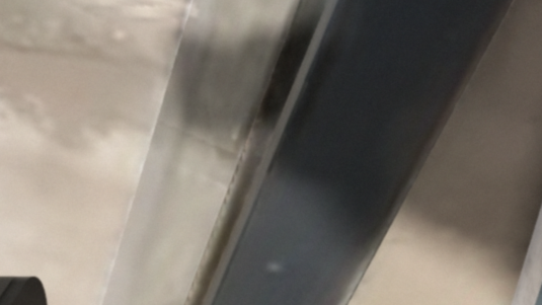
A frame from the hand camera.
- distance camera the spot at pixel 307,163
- 0.211 m.
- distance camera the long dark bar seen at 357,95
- 0.199 m.
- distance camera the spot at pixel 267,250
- 0.229 m.
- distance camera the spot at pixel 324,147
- 0.208 m.
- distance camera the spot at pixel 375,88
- 0.197 m.
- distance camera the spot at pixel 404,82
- 0.195 m.
